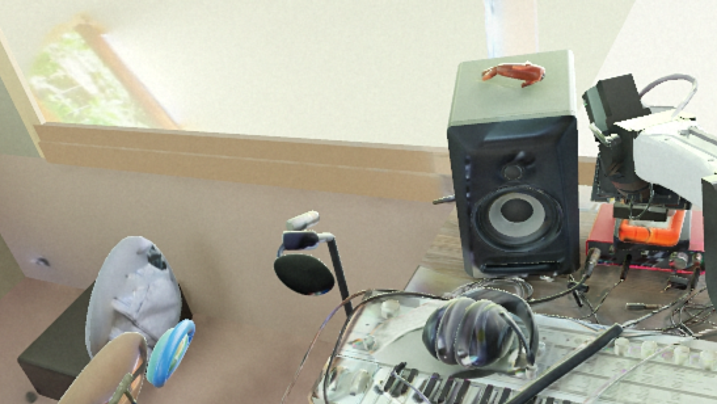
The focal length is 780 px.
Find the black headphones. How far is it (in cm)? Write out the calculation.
Position in the image: (456, 337)
Edges: (423, 327), (538, 327)
Apparent span = 538 - 423 = 115 px
True span ~ 14.8 cm
Distance = focal length * true span / apparent span = 780 * 14.8 / 115 = 100.4 cm
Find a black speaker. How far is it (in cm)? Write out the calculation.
Position in the image: (490, 165)
Edges: (451, 167), (577, 162)
Apparent span = sqrt((577 - 451)**2 + (167 - 162)**2) = 126 px
True span ~ 17.4 cm
Distance = focal length * true span / apparent span = 780 * 17.4 / 126 = 107.7 cm
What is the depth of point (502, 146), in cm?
108.3
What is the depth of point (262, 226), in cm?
217.4
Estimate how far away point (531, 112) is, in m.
1.08
